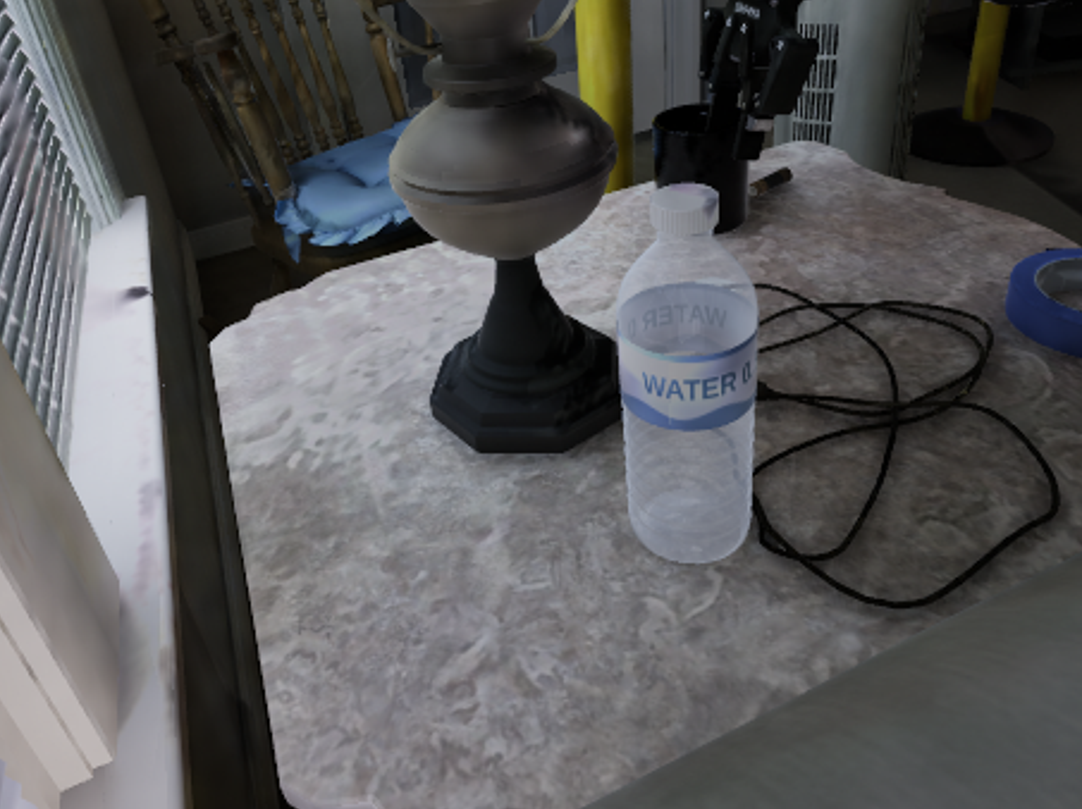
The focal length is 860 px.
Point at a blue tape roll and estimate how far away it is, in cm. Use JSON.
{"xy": [1040, 275], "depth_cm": 59.2}
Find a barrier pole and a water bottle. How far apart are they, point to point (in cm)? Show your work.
Barrier pole: pixel (994, 141), depth ≈ 206.2 cm
Water bottle: pixel (698, 490), depth ≈ 41.2 cm
Difference in the image plane ≈ 122.1 cm
Depth difference = 206.2 − 41.2 = 165.0 cm
Straight-line distance = √(difference in the image plane² + depth difference²) = √(122.1² + 165.0²) = 205.3 cm
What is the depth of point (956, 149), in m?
2.081
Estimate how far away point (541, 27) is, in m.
2.230
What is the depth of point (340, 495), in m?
0.524
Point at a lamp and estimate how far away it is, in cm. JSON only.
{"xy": [521, 175], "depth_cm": 44.5}
